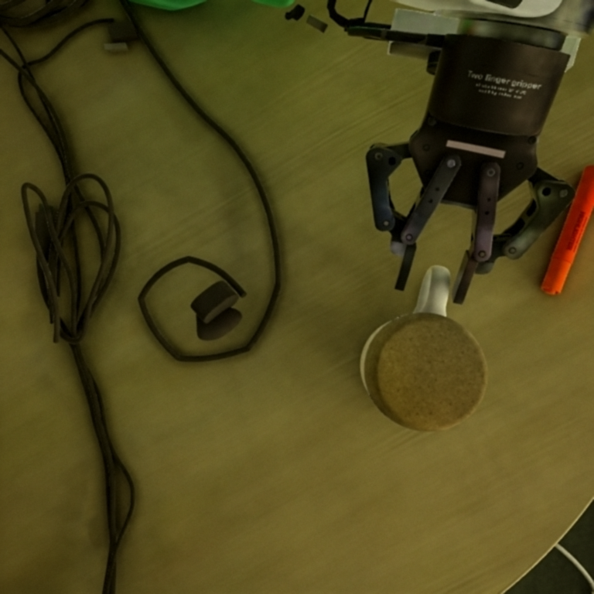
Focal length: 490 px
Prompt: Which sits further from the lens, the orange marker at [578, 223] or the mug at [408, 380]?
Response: The orange marker.

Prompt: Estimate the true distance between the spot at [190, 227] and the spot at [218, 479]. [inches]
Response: 9.4 inches.

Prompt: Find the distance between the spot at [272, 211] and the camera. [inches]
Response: 18.5 inches.

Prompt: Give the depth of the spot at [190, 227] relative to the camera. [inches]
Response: 18.7 inches.

